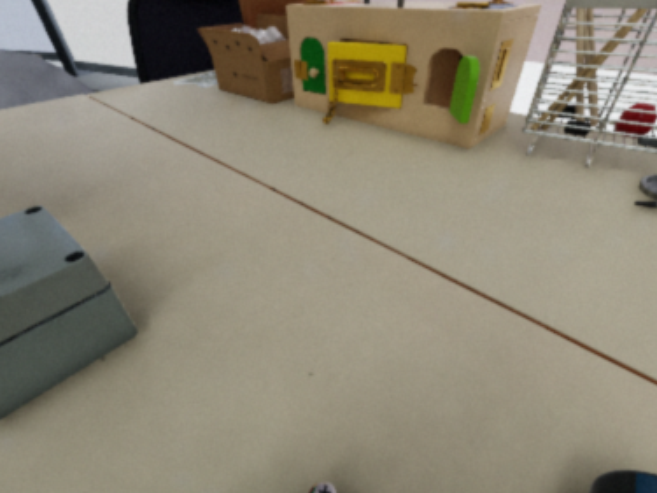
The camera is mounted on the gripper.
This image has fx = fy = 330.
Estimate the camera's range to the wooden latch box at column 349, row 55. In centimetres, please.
43.5 centimetres
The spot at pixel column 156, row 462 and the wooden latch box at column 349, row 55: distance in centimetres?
45.3 centimetres
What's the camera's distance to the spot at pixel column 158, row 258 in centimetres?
25.8 centimetres
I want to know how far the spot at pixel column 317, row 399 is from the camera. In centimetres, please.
16.2 centimetres
